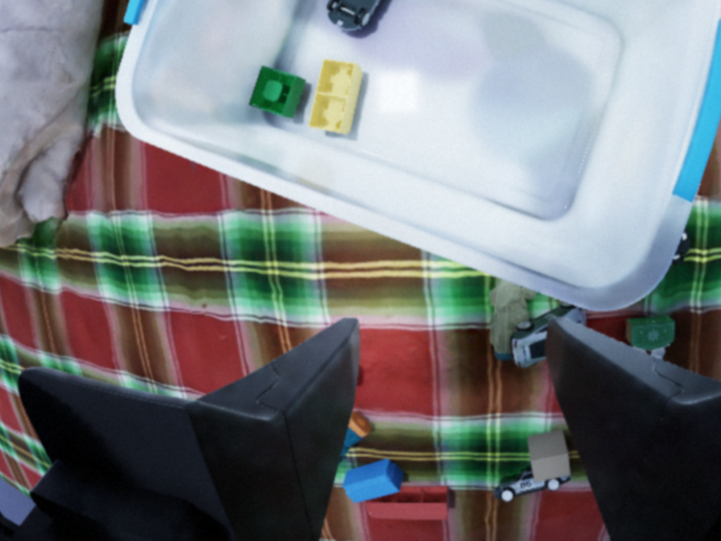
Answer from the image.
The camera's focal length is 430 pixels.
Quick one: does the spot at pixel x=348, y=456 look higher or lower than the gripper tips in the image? Lower
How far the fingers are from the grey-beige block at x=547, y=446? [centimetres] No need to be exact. 22 cm
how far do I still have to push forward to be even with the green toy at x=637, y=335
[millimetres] 129 mm
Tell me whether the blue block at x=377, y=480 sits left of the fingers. Yes
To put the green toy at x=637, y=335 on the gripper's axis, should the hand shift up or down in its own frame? Down
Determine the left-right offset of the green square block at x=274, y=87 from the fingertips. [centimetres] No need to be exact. Left by 10 cm
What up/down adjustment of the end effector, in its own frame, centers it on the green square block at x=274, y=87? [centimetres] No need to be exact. Up by 8 cm
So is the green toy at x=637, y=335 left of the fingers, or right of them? Right
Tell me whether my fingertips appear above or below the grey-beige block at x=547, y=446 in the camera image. Above
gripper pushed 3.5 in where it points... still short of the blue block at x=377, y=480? Yes
